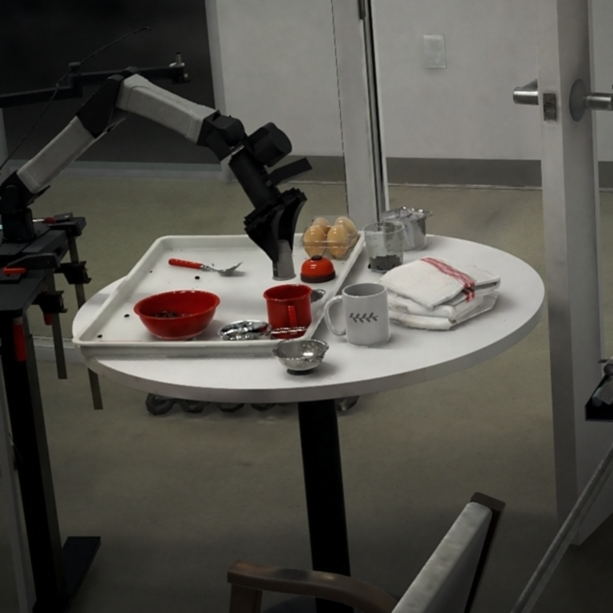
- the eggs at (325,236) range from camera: 4.7 m
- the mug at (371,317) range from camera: 4.2 m
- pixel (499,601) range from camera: 4.8 m
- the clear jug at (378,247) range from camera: 4.6 m
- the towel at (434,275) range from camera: 4.3 m
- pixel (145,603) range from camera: 4.9 m
